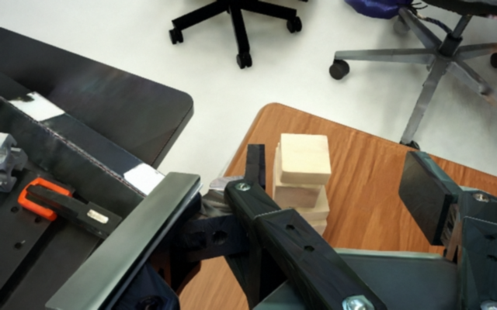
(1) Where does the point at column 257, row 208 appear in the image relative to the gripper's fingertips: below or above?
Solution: below
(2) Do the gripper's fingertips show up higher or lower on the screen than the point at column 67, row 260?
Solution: higher
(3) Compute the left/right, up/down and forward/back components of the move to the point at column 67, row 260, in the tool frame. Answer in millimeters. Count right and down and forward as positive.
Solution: (-193, 144, 109)
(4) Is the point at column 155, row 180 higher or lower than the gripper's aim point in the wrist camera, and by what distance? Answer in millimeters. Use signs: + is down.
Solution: 98
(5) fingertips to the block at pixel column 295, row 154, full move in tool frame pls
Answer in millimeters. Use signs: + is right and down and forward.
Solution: (-9, 24, 66)
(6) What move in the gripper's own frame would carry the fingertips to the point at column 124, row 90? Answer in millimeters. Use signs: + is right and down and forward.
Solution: (-185, 39, 276)
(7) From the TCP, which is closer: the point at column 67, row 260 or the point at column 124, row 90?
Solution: point at column 67, row 260
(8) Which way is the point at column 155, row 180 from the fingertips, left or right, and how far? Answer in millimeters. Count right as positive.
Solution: -129
